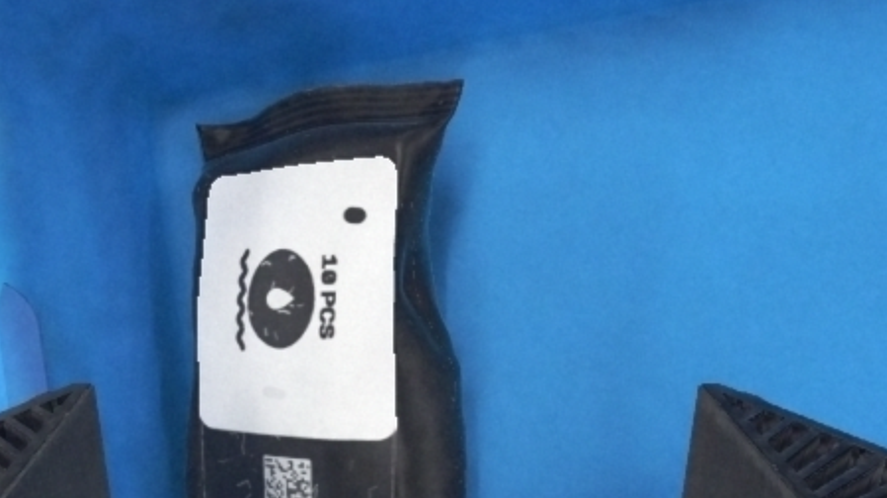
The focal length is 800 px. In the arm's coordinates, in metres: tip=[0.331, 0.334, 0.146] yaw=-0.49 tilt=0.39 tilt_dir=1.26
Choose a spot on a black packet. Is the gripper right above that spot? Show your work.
Black packet: pixel (372, 382)
Where the gripper would land: (409, 389)
Gap right in the picture ≈ -0.008 m
Gap up in the picture ≈ 0.002 m
Picture right, in the arm's axes = (cos(yaw), sin(yaw)) = (cos(-0.49), sin(-0.49)) = (0.882, -0.471)
Picture up, in the arm's axes = (-sin(yaw), cos(yaw)) = (0.471, 0.882)
Move = gap right · picture right + gap up · picture up = -0.008 · (0.882, -0.471) + 0.002 · (0.471, 0.882) = (-0.006, 0.006) m
Target = tip + move = (0.331, 0.334) + (-0.006, 0.006) = (0.325, 0.340) m
Length of the move = √((-0.006)² + 0.006²) = 0.008 m
Lined up (within 0.02 m)? 0.008 < 0.02, so yes
